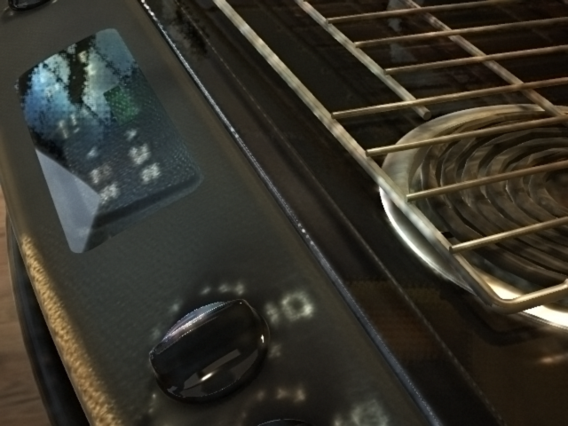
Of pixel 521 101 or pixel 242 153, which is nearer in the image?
pixel 242 153

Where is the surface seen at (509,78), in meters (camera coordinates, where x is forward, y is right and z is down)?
(0.610, 0.144, -0.086)

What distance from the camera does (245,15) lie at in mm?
714

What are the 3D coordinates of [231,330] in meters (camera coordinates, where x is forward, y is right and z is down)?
(0.411, -0.023, 0.051)

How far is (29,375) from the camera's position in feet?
5.328

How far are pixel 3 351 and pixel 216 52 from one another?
1166 mm

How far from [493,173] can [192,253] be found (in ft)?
0.558

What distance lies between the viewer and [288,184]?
511 mm

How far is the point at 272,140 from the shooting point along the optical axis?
0.551m

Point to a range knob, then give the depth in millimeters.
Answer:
[196, 362], 409 millimeters

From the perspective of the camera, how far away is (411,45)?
0.686m

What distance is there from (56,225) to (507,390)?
27.5 cm

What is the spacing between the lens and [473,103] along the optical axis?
2.011 ft

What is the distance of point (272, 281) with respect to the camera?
0.447m

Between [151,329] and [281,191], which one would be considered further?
[281,191]

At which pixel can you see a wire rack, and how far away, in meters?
(406, 201), 0.481 meters

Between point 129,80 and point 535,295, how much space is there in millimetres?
320

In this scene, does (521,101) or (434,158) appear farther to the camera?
(521,101)

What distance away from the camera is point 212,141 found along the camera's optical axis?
0.547 meters
